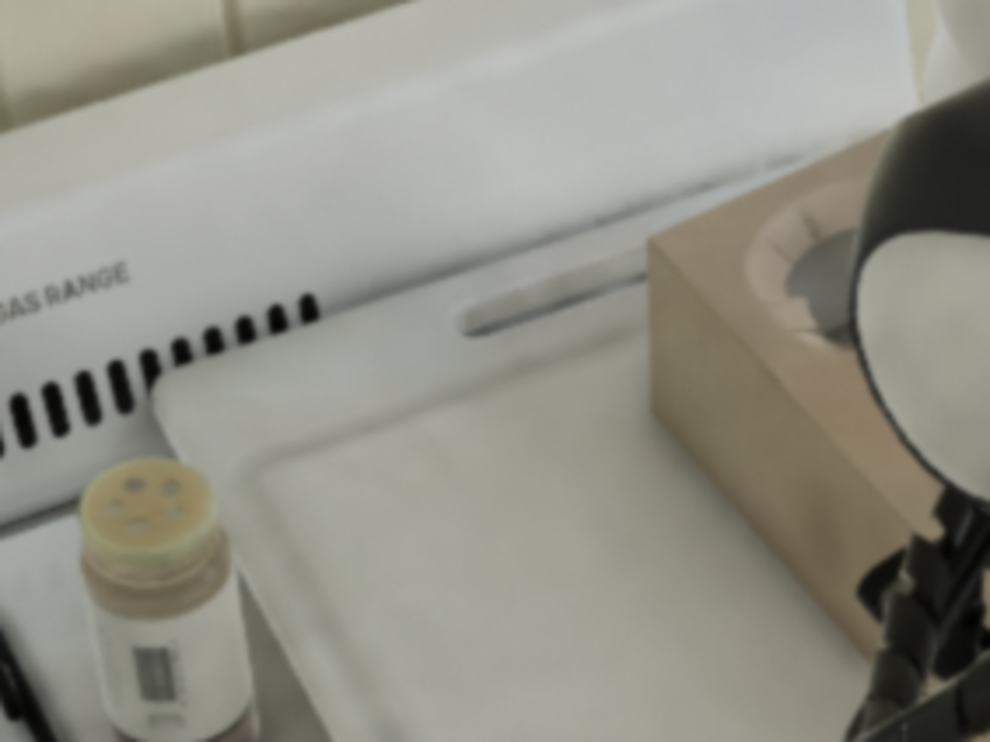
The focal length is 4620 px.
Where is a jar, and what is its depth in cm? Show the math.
Position in the image: (162, 652)
Edges: (98, 669), (247, 646)
Size in pixels = √((247 - 98)² + (669 - 646)²) = 151 px
Real size ≈ 4.5 cm
Distance from the camera = focal length × real size / size in pixels = 4620 × 4.5 / 151 = 137.7 cm
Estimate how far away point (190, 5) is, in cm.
149.5
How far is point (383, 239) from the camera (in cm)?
150.1
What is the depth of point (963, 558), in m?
1.044
